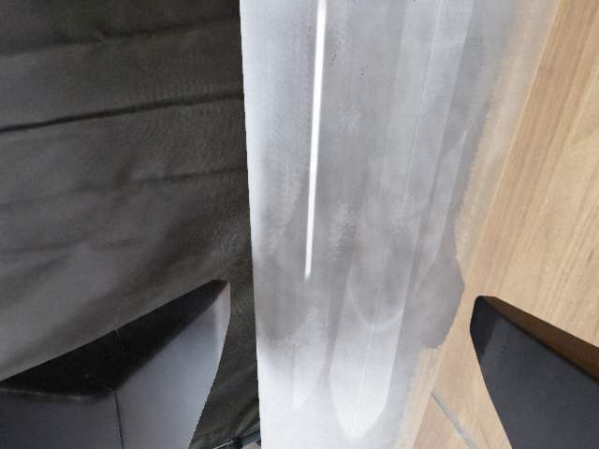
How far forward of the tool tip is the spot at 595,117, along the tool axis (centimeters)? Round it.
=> 27 centimeters
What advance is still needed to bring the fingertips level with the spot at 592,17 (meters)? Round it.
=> 0.28 meters
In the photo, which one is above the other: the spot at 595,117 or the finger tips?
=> the spot at 595,117
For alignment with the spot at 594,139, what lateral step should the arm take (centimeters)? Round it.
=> right by 21 centimeters
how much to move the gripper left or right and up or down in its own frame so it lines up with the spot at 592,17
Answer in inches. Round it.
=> right by 8 inches, up by 4 inches
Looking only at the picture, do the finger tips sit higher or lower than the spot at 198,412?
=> higher
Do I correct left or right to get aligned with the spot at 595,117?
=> right
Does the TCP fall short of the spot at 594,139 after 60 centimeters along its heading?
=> no
